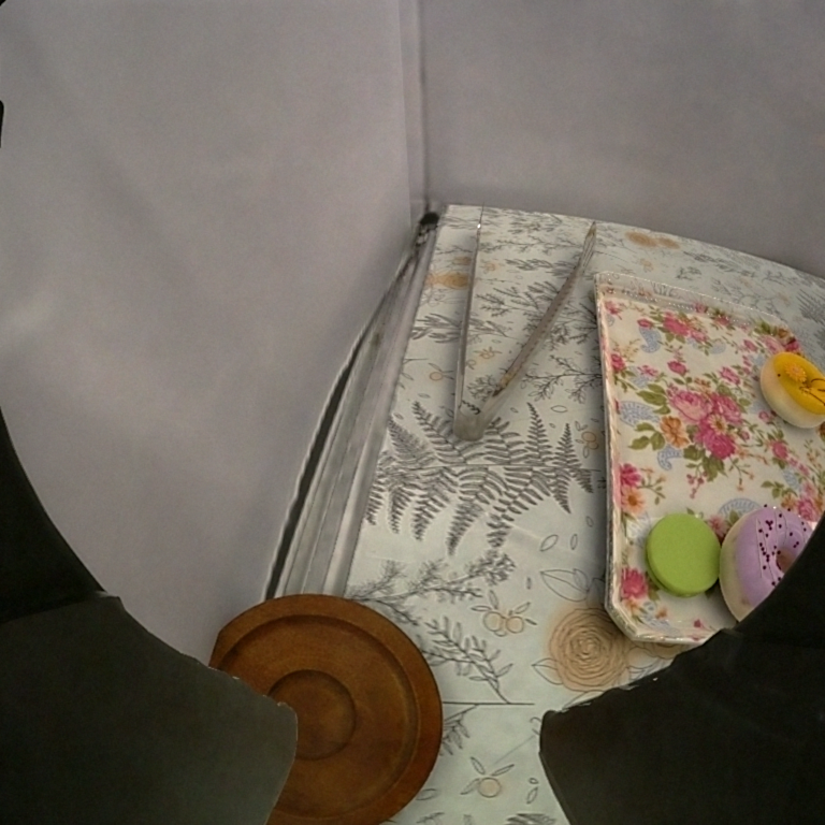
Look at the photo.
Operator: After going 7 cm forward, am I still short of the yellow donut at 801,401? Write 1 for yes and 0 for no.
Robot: 1
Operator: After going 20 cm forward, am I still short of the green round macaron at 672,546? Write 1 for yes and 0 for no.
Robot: 0
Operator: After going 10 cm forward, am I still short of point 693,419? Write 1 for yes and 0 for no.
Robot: 1
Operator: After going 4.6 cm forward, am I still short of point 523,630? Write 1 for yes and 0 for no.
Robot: 1
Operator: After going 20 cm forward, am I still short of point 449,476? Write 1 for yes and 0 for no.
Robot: 0
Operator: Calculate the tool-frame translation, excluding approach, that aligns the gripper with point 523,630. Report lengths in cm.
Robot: 4.9 to the right, 2.6 down
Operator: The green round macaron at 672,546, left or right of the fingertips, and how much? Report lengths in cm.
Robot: 12.9 to the right
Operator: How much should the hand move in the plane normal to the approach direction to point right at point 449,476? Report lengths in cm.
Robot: 1.9 to the right, 4.2 up
